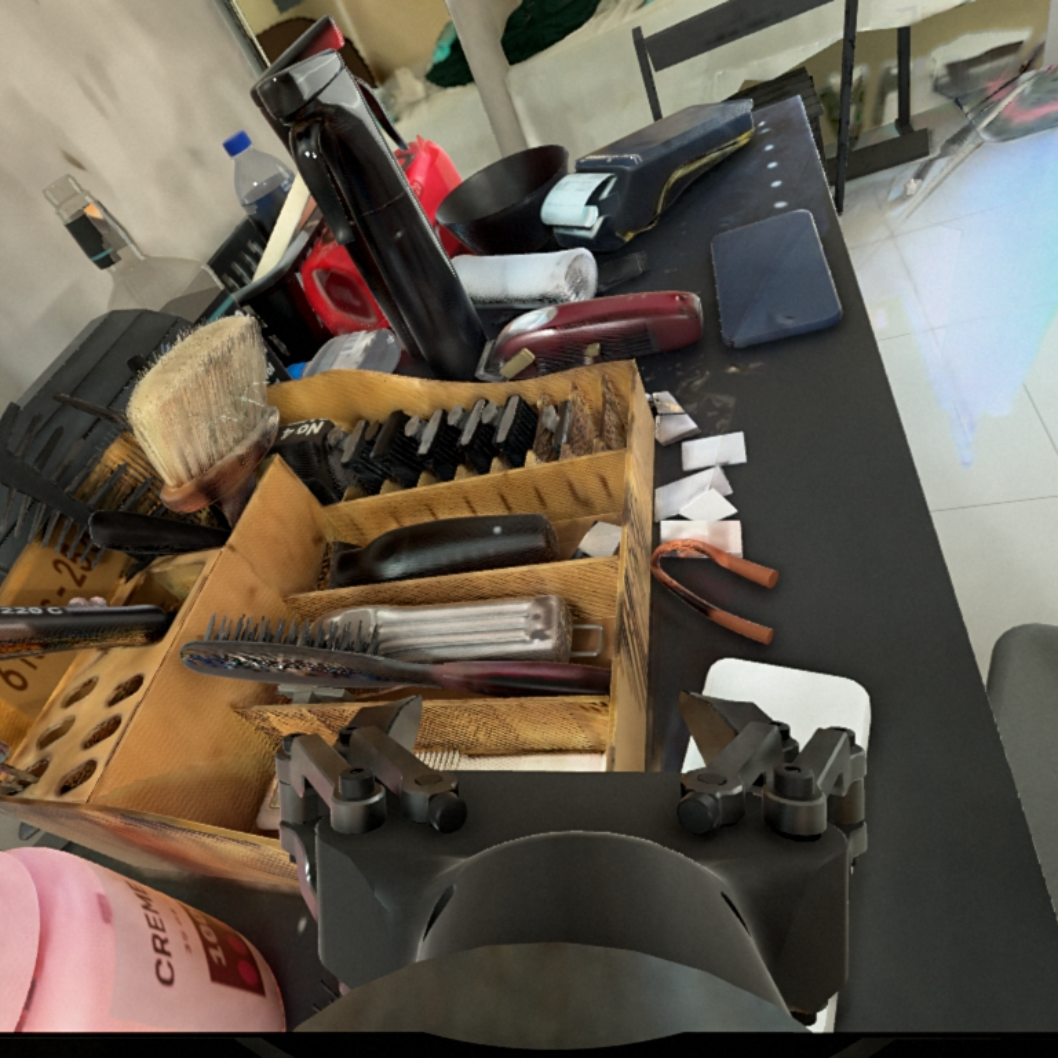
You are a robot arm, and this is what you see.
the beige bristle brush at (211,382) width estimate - 3.6 inches
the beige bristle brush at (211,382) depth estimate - 14.8 inches
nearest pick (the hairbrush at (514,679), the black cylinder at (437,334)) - the hairbrush
